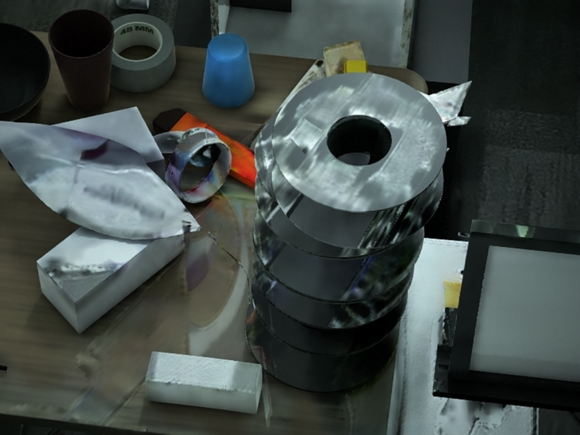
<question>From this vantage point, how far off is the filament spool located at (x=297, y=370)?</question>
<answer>2.45 m.</answer>
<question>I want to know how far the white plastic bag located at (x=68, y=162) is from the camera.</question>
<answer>2.54 m.</answer>
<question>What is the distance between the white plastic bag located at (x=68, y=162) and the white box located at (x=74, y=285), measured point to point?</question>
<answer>0.19 m.</answer>
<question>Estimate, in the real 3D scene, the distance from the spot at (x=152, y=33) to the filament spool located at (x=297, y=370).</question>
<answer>0.58 m.</answer>
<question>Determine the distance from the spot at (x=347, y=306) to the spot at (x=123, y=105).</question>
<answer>0.55 m.</answer>
